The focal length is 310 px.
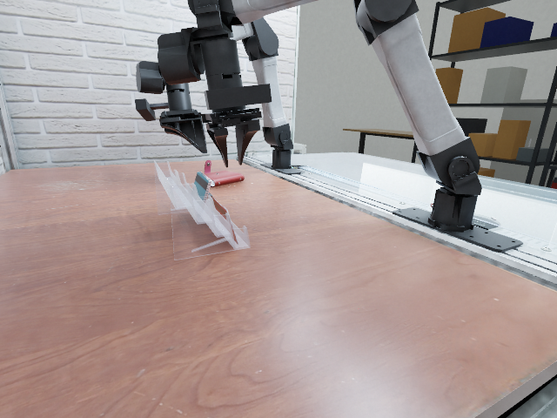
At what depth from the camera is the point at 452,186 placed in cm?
48.8

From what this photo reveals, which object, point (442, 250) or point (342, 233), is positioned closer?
point (442, 250)

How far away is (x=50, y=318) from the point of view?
11.09 inches

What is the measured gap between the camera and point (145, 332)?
26.8 cm

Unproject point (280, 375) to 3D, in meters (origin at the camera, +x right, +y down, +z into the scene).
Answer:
(0.002, 0.122, 0.228)

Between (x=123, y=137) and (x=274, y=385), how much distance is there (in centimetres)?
108.3

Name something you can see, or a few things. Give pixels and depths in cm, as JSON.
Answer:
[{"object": "red card holder", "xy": [224, 175], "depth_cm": 81.5}, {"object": "clear plastic holder", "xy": [192, 228], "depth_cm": 39.3}]

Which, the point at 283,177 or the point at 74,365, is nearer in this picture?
the point at 74,365

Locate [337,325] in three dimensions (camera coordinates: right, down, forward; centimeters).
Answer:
(5.4, 10.6, 28.4)

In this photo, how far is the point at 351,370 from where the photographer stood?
0.769 feet

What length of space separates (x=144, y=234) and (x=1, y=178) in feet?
2.006

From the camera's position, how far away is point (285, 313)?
299mm

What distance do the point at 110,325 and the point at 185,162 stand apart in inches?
36.08

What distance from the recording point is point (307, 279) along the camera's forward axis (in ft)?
1.179

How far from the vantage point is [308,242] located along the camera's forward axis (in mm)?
463

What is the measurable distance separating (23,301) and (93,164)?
885mm

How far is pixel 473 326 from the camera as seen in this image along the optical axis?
0.287 meters

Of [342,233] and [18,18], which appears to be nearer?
[342,233]
